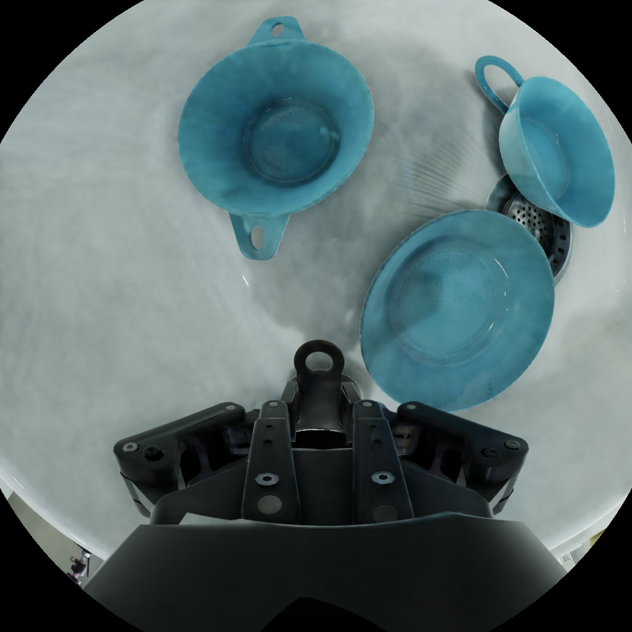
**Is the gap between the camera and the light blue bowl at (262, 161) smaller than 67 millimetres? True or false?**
False.

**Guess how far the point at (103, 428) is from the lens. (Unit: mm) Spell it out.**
Seventy-four millimetres.

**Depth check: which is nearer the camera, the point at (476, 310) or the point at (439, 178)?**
The point at (439, 178).

